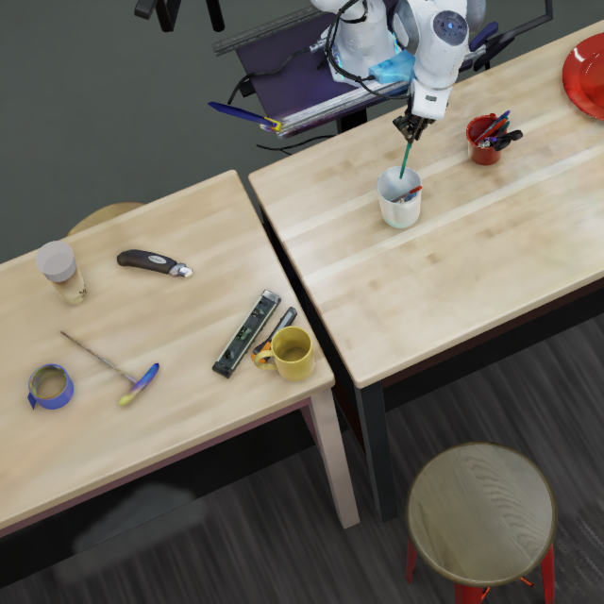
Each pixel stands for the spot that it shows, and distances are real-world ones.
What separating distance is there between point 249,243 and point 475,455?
0.71 meters

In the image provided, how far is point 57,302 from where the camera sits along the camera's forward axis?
2.91 metres

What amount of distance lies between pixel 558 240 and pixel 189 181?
1653 mm

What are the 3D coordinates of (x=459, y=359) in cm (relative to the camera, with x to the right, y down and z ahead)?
(46.3, 16.8, 382.3)

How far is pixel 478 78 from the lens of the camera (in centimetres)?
307.2

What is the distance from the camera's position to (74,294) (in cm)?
286.0

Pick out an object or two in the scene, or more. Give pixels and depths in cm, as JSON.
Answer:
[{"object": "bubble tea cup", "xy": [52, 256], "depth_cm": 277.2}, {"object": "yellow mug", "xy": [292, 359], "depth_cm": 277.7}, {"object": "blue tape roll", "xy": [62, 397], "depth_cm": 275.8}]

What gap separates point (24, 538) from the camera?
12.166ft

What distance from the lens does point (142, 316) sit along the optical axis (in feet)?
9.41

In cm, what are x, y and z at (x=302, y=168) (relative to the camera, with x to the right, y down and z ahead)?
(0.1, -30.9, 300.8)

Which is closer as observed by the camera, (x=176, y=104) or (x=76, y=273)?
(x=76, y=273)

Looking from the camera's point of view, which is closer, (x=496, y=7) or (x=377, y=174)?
(x=377, y=174)

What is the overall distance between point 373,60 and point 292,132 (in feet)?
0.86

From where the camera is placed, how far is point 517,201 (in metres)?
2.90

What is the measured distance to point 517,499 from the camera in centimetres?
290.7

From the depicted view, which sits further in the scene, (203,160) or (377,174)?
(203,160)

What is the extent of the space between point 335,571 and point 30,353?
46.18 inches

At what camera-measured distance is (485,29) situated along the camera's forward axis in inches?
125.66
